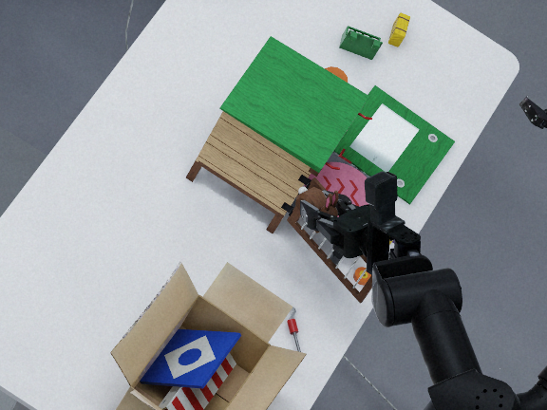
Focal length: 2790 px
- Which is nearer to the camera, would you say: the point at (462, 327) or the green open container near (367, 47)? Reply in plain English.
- Of the two, the point at (462, 327) and the green open container near (367, 47), the one nearest the camera is the point at (462, 327).
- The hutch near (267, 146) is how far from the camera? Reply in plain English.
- The photo places the hutch near (267, 146) at a depth of 14.9 ft.
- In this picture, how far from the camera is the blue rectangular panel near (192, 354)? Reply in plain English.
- From the lens, the blue rectangular panel near (192, 354) is about 14.6 ft away.
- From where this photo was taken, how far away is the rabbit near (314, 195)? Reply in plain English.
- The estimated depth of the rabbit near (314, 195) from the camera is 14.7 ft.
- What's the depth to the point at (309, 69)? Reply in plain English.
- The distance between the lens and the point at (309, 69) is 15.2 ft.
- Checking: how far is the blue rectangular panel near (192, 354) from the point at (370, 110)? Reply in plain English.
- The real-world distance between the blue rectangular panel near (192, 354) and the point at (370, 110) is approximately 2.2 ft.
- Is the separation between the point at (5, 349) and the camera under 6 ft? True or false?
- false
